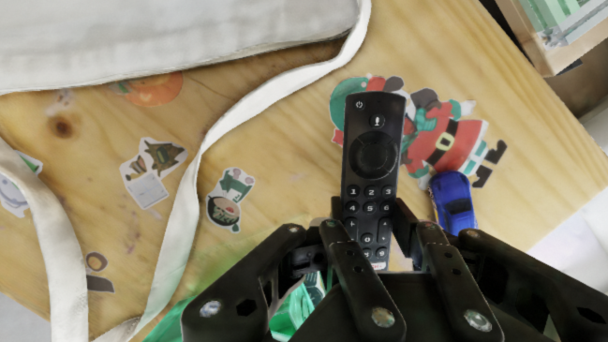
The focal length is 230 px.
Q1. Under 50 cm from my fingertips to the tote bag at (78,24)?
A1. Yep.

